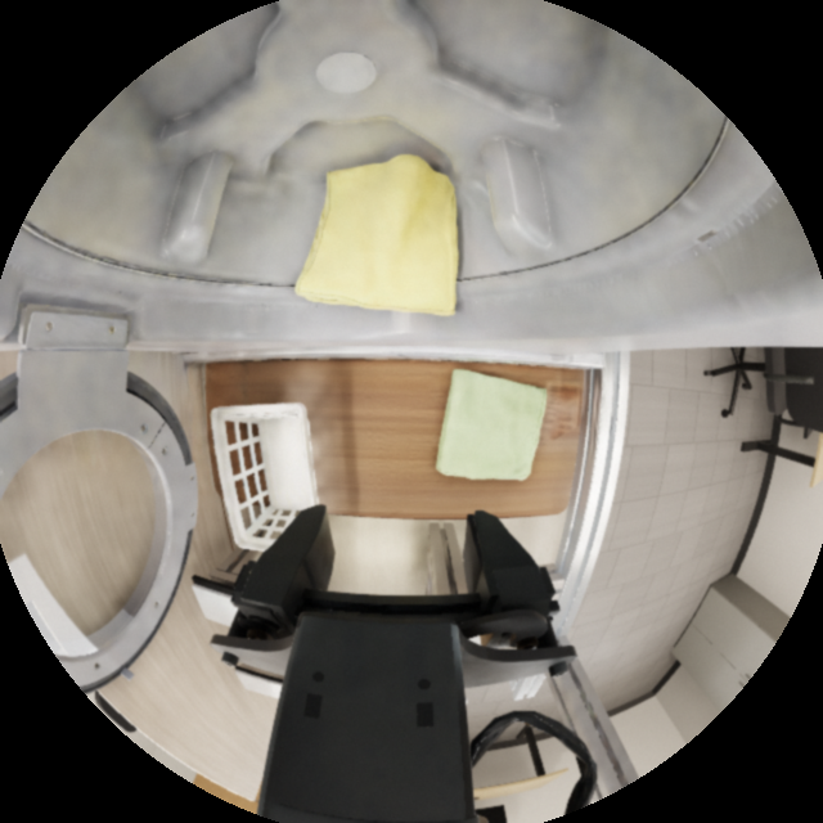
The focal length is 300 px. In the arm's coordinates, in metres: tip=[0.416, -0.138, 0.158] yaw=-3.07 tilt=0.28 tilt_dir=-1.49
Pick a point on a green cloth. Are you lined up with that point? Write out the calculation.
Green cloth: at (497, 414)
Going straight down, the gripper lands at: (406, 428)
Error right in the image ≈ 0.092 m
Error up in the image ≈ 0.015 m
Image right, in the arm's axes = (cos(yaw), sin(yaw)) = (cos(-3.07), sin(-3.07)) = (-0.997, -0.072)
Image up, in the arm's axes = (-sin(yaw), cos(yaw)) = (0.072, -0.997)
Move = error right * image right + error up * image up = 0.092 * (-0.997, -0.072) + 0.015 * (0.072, -0.997) = (-0.091, -0.022) m
New position = tip + move = (0.416, -0.138) + (-0.091, -0.022) = (0.325, -0.160) m
Length of the move = sqrt((-0.091)^2 + (-0.022)^2) = 0.094 m
Lined up (within 0.02 m)? 0.094 >= 0.02, so no
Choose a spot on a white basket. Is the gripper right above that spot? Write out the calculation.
White basket: at (279, 454)
Going straight down, the gripper lands at: (406, 428)
Error right in the image ≈ -0.142 m
Error up in the image ≈ -0.030 m
Image right, in the arm's axes = (cos(yaw), sin(yaw)) = (cos(-3.07), sin(-3.07)) = (-0.997, -0.072)
Image up, in the arm's axes = (-sin(yaw), cos(yaw)) = (0.072, -0.997)
Move = error right * image right + error up * image up = -0.142 * (-0.997, -0.072) + (-0.030) * (0.072, -0.997) = (0.139, 0.040) m
New position = tip + move = (0.416, -0.138) + (0.139, 0.040) = (0.555, -0.098) m
Length of the move = sqrt(0.139^2 + 0.040^2) = 0.145 m
Lined up (within 0.02 m)? 0.145 >= 0.02, so no
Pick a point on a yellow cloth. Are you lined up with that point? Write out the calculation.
Yellow cloth: at (374, 230)
Going straight down, the gripper lands at: (406, 428)
Error right in the image ≈ -0.017 m
Error up in the image ≈ 0.146 m
Image right, in the arm's axes = (cos(yaw), sin(yaw)) = (cos(-3.07), sin(-3.07)) = (-0.997, -0.072)
Image up, in the arm's axes = (-sin(yaw), cos(yaw)) = (0.072, -0.997)
Move = error right * image right + error up * image up = -0.017 * (-0.997, -0.072) + 0.146 * (0.072, -0.997) = (0.027, -0.144) m
New position = tip + move = (0.416, -0.138) + (0.027, -0.144) = (0.443, -0.282) m
Length of the move = sqrt(0.027^2 + (-0.144)^2) = 0.147 m
Lined up (within 0.02 m)? 0.147 >= 0.02, so no
